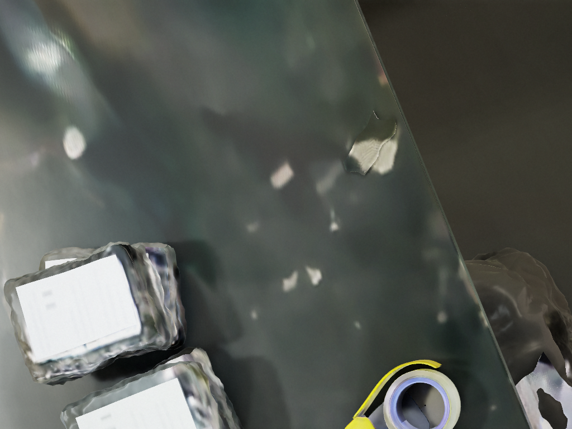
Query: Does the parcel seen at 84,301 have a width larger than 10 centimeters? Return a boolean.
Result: true
